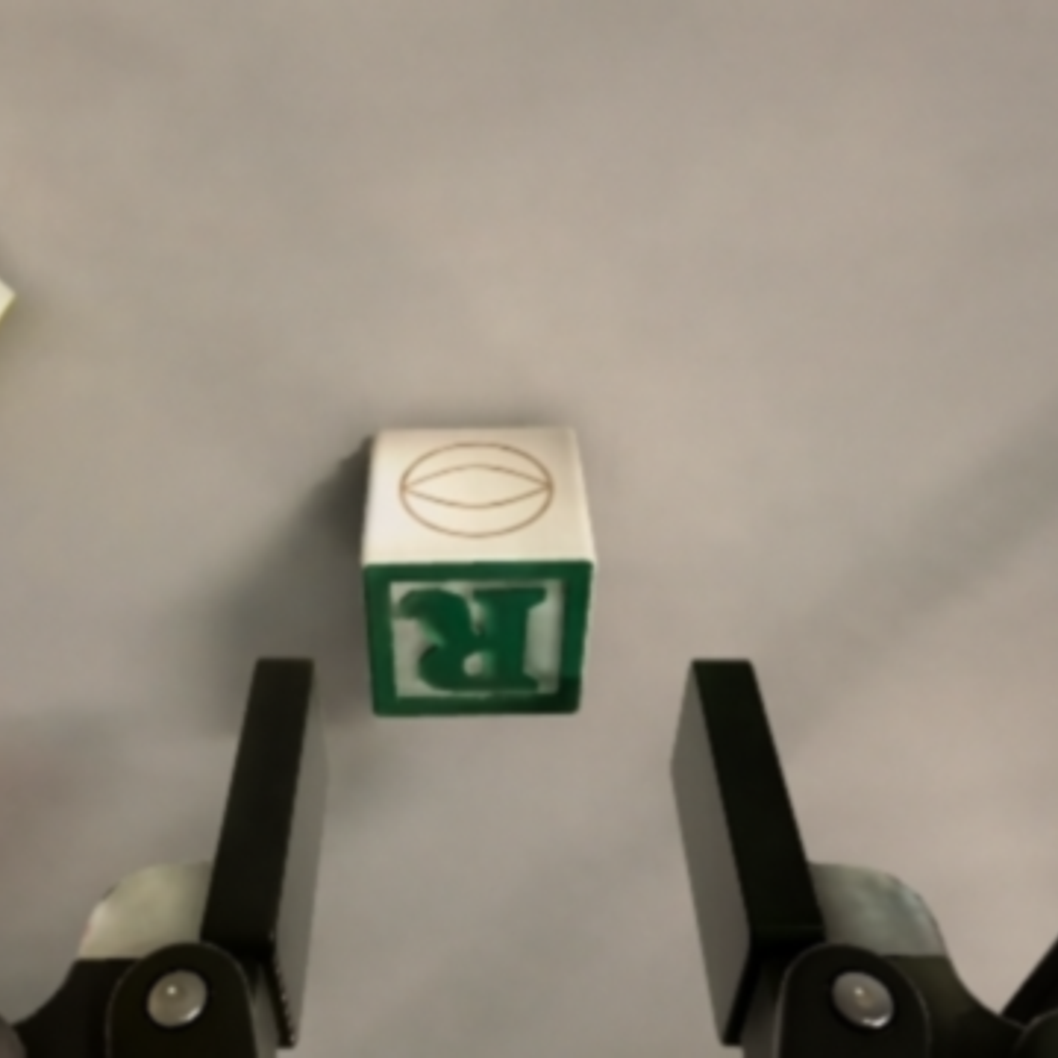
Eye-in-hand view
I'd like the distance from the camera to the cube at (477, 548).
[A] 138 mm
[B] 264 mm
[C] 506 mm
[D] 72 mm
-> A
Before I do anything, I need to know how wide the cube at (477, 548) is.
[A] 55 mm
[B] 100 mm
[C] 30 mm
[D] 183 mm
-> C
